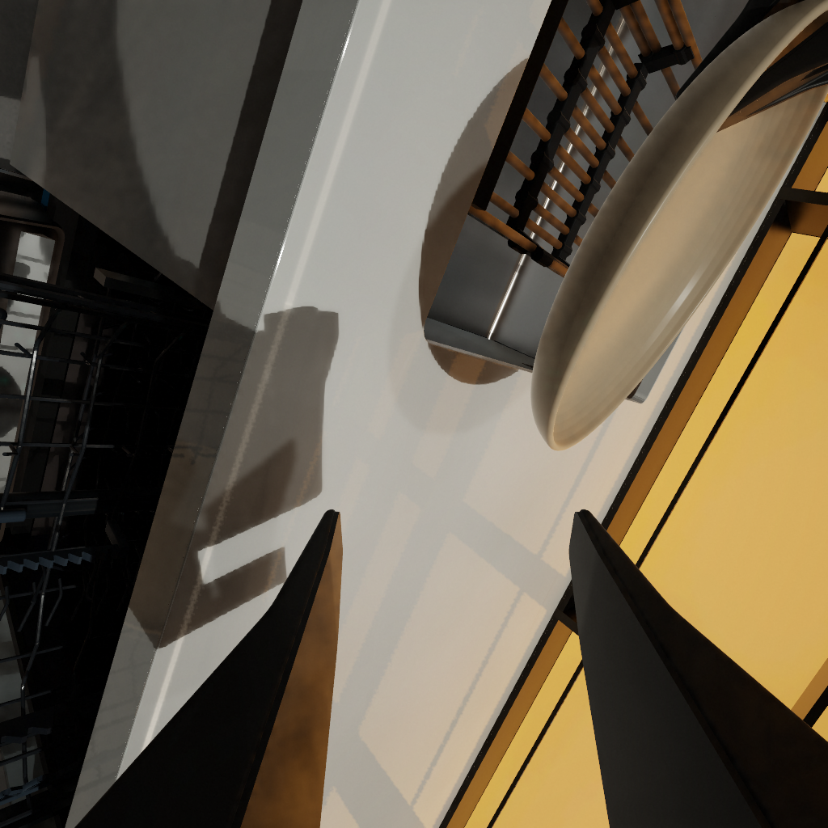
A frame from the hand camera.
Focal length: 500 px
Depth-wise, along the approach, the beige plate at x=694, y=235 lies in front of the fingers by 205 millimetres.
From the end effector fingertips to the black dish rack at x=529, y=195 it is 383 millimetres.
Measured at the fingertips, my distance to the point at x=678, y=332 is 260 millimetres.
Before approaching the beige plate at x=694, y=235, the arm must first move 148 millimetres right and 45 millimetres up.
For the fingertips to be even with the point at x=258, y=82, the arm must advance 216 millimetres.
Compared with the fingertips, the point at x=403, y=438 sits off to the side by 16 millimetres left.
Seen from the wrist camera, the point at x=258, y=82 sits off the gripper axis vertically, at 119 millimetres up.
